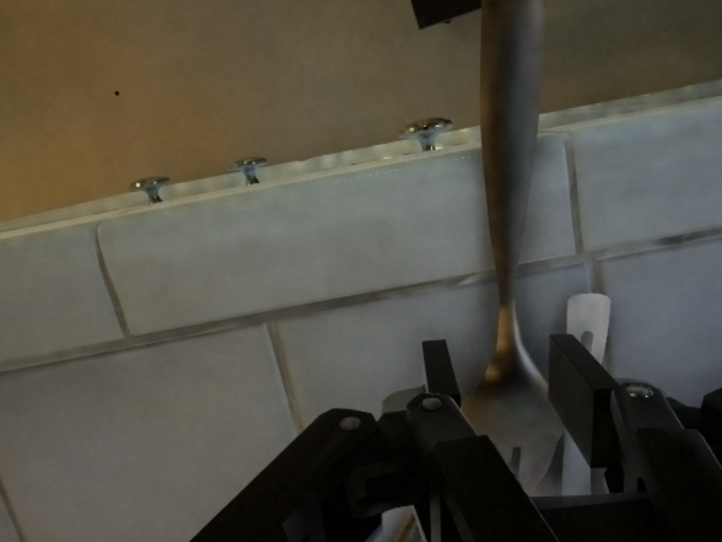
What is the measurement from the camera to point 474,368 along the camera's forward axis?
0.195m

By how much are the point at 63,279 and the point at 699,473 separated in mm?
189

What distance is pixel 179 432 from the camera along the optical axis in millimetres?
206

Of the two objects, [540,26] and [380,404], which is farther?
[380,404]

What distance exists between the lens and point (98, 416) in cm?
20.6

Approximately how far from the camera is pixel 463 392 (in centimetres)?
19.8

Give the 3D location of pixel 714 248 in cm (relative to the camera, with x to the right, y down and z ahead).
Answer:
(12.0, -0.7, 18.1)

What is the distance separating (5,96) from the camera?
1.084 metres

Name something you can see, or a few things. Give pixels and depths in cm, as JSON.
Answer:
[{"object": "metal fork", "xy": [507, 64], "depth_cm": 16.2}, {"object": "knob", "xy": [425, 129], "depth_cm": 29.3}]

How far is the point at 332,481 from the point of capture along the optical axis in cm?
10.5

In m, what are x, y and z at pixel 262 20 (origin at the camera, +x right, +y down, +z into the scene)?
(-0.176, -0.452, 1.028)

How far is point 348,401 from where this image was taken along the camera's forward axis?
0.200 metres

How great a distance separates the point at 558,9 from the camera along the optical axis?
0.996 m

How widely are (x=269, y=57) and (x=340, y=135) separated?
0.188 m

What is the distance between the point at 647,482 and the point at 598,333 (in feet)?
0.335

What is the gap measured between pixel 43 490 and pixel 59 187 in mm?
1044

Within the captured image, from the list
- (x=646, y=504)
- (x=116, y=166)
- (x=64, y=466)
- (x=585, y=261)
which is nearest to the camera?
(x=646, y=504)
